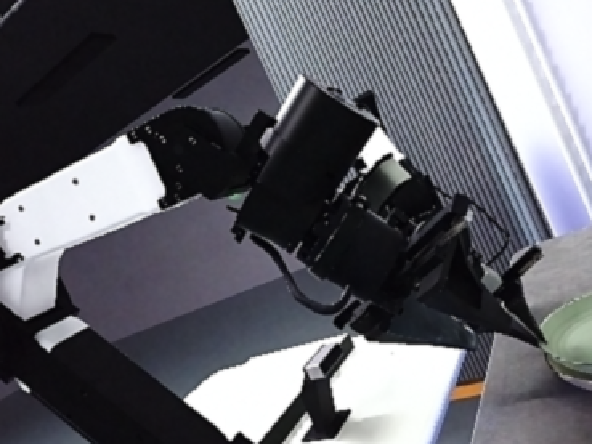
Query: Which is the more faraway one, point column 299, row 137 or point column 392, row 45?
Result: When point column 299, row 137 and point column 392, row 45 are compared by camera distance, the farther is point column 392, row 45.
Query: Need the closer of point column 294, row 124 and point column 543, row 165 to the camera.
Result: Of point column 294, row 124 and point column 543, row 165, the shallower in depth is point column 294, row 124.
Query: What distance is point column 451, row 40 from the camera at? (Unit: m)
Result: Judging by eye, point column 451, row 40 is 1.81 m from the camera.
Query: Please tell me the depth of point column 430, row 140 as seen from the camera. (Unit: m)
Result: In this image, the depth of point column 430, row 140 is roughly 1.94 m.
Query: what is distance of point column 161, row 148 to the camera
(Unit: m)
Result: Looking through the camera, point column 161, row 148 is about 0.34 m away.
